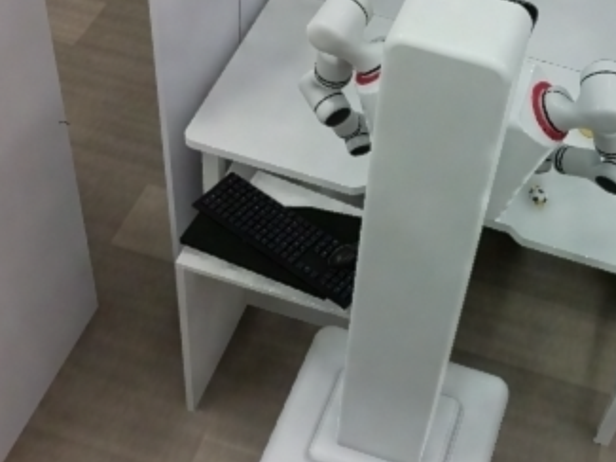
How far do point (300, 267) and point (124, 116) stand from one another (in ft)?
4.716

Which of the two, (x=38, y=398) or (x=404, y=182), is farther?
(x=38, y=398)

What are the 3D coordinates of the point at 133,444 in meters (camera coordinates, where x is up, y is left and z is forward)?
(-0.542, 0.440, 2.808)

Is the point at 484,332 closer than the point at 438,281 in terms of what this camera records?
No

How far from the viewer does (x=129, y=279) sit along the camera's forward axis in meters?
3.151

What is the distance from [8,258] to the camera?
2.467m

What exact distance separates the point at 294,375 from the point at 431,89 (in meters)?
1.517

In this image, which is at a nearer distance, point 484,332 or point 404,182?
point 404,182

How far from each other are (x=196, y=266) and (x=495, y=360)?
102.0 cm

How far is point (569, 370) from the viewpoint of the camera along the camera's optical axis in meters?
3.001

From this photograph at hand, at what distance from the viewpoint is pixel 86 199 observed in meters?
3.341

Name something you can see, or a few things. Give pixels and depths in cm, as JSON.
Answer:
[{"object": "black flat rectangular slab", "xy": [218, 243], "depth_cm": 240.0}, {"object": "keyboard", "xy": [277, 243], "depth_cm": 238.4}, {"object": "white rectangular slab", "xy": [281, 192], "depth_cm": 252.3}]

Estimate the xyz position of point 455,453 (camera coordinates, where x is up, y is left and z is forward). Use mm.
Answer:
(-509, -338, 2457)

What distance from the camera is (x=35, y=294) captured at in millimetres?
2656

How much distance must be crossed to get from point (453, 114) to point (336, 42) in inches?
12.67

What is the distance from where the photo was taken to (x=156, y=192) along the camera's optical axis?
3.373 metres

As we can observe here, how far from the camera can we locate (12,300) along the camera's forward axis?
2.546m

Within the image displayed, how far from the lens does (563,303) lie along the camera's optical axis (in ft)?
10.346
